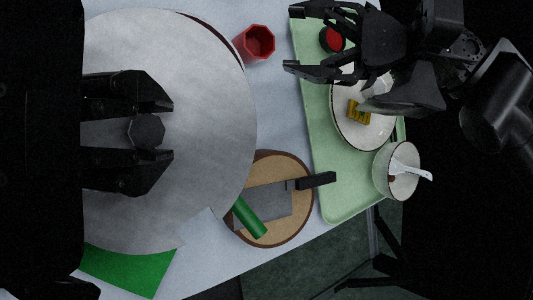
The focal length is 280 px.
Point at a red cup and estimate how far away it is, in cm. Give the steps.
Location: (261, 40)
Endpoints: (246, 27), (264, 60)
Apparent size = √((264 − 246)² + (60 − 27)²) = 38 px
Real size ≈ 4.9 cm
Distance = focal length × real size ÷ apparent size = 280 × 4.9 ÷ 38 = 36.1 cm
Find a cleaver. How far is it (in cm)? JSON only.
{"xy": [278, 195], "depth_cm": 38.6}
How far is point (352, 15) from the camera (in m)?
0.336
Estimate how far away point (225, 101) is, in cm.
19.6
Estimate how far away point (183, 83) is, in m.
0.178
